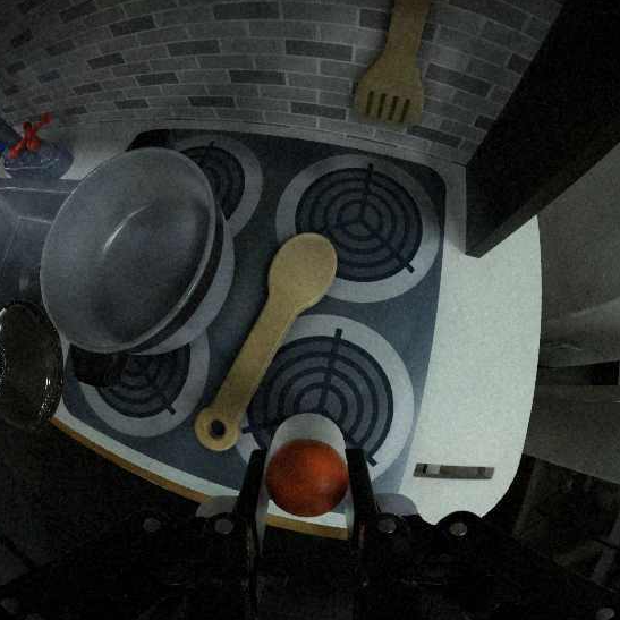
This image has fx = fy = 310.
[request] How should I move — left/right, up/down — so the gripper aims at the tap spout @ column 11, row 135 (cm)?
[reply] left 30.7 centimetres / up 22.0 centimetres
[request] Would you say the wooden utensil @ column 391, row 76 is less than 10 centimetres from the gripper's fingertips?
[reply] no
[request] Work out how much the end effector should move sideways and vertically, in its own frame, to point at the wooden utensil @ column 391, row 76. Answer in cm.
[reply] right 5.0 centimetres / up 19.6 centimetres
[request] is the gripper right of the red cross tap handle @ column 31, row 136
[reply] yes
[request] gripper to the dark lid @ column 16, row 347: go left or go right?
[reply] left
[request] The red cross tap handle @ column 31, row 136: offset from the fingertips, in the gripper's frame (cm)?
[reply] left 26.2 centimetres / up 20.6 centimetres / forward 8.7 centimetres
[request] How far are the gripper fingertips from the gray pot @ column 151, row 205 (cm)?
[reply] 20.8 centimetres
